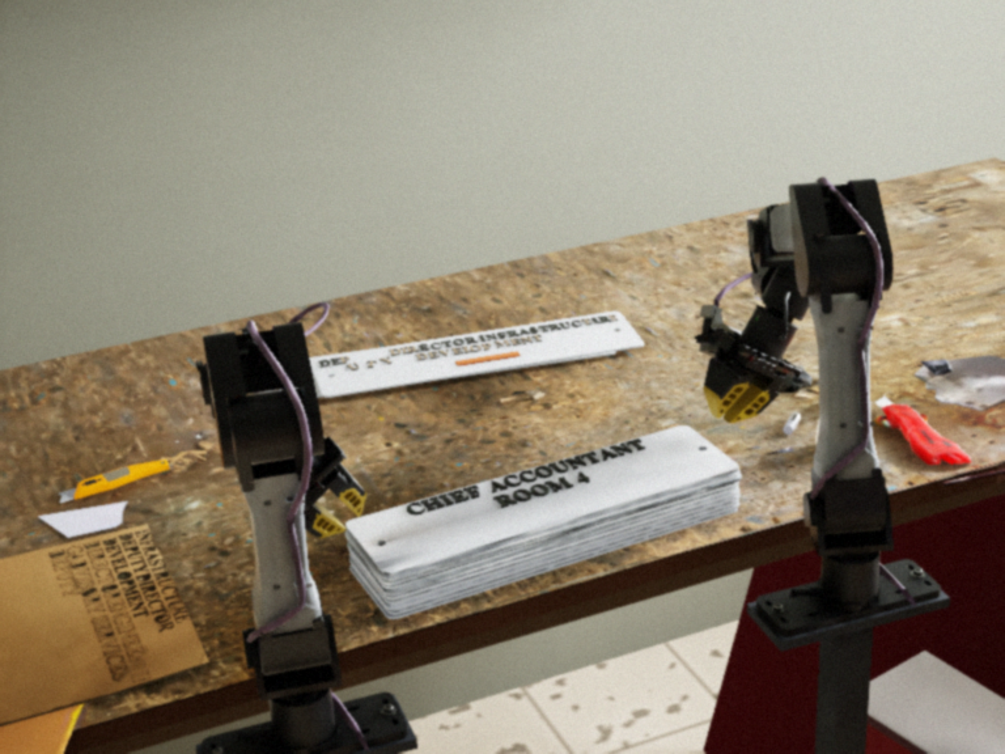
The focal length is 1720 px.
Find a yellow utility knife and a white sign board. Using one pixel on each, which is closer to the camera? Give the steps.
Yellow utility knife: at (160, 466), depth: about 223.5 cm
White sign board: at (562, 334), depth: about 252.9 cm
Depths: 223.5 < 252.9
Closer: yellow utility knife
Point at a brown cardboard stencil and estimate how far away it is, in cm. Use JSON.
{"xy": [73, 594], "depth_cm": 197.8}
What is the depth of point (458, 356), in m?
2.478
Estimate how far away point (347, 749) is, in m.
1.709
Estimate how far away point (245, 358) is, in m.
1.560
